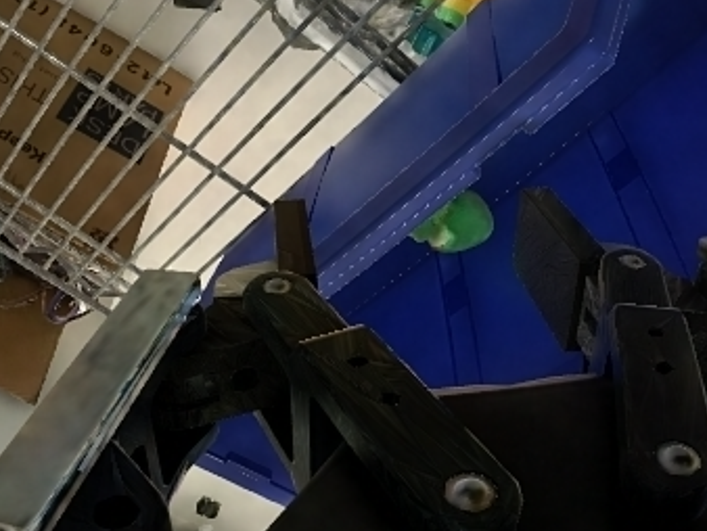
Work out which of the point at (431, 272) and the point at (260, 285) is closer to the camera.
The point at (260, 285)
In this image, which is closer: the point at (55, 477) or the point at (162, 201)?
The point at (55, 477)
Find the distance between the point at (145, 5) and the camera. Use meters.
1.07 m
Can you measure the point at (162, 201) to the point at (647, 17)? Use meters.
1.14 m
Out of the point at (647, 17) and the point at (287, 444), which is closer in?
The point at (287, 444)
